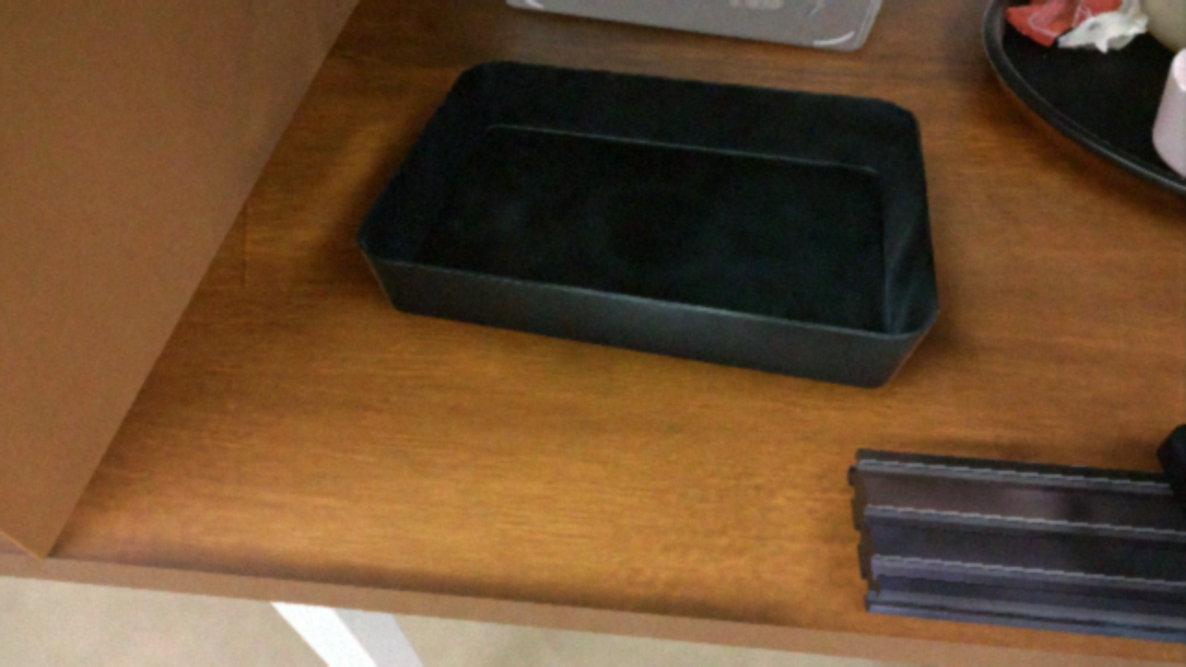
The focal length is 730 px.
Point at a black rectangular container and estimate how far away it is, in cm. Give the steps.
Location: (577, 247)
Opposite edges: (396, 167), (933, 253)
Span in pixels = √((933 − 396)² + (253 − 167)²) = 544 px
True span ≈ 27.5 cm
Distance = focal length × true span ÷ span in pixels = 730 × 27.5 ÷ 544 = 36.9 cm
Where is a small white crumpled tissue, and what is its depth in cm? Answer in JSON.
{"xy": [1118, 26], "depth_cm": 51.2}
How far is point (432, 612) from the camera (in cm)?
29.5
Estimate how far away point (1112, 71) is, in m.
0.507
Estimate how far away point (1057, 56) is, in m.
0.522
